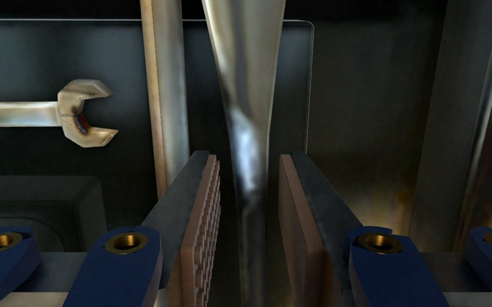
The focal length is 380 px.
Query: If the hand keeps moving straight where it points, how far until the fingertips are level with the combination wrench at pixel [72, 127]?
1) 0.013 m 2) 0.006 m 3) 0.028 m
Result: 3
Query: Which horizontal and vertical shift centers the end effector on the combination wrench at pixel [72, 127]?
1) right 0.064 m, up 0.012 m 2) left 0.064 m, up 0.012 m
Result: 2
